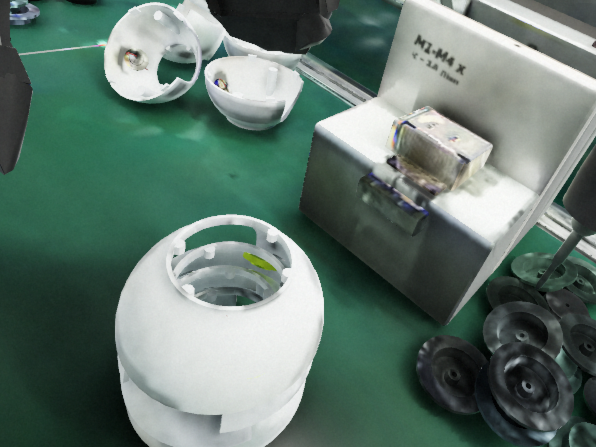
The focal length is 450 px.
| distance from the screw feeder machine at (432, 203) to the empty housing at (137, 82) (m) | 0.275 |
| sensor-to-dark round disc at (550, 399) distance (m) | 0.202 |
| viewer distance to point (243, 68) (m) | 0.389 |
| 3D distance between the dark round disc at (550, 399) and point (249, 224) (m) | 0.162 |
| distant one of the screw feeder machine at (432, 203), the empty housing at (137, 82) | empty housing |
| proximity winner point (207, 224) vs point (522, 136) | point (207, 224) |
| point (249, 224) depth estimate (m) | 0.180 |
